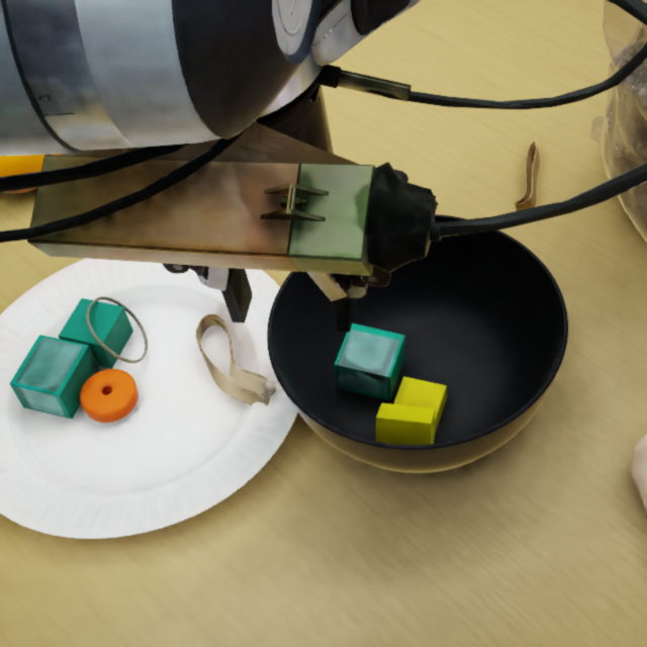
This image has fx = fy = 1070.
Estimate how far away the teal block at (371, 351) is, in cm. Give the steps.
Physical size ≈ 4.1 cm
Opposite edges: (361, 394), (377, 328)
Size in pixels = √((377 − 361)² + (394 − 328)²) = 68 px
Depth = focal length × physical size ÷ size in pixels = 1070 × 4.1 ÷ 68 = 64.5 cm
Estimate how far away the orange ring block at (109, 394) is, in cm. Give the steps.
Physical size ≈ 3.6 cm
Opposite edges: (82, 409), (135, 382)
Size in pixels = √((135 − 82)² + (409 − 382)²) = 59 px
Depth = focal length × physical size ÷ size in pixels = 1070 × 3.6 ÷ 59 = 65.3 cm
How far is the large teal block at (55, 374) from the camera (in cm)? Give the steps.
Physical size ≈ 5.0 cm
Opposite edges: (36, 410), (74, 341)
Size in pixels = √((74 − 36)² + (410 − 341)²) = 79 px
Depth = focal length × physical size ÷ size in pixels = 1070 × 5.0 ÷ 79 = 67.7 cm
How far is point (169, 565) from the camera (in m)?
0.60
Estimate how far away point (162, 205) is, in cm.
40.5
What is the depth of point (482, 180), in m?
0.77
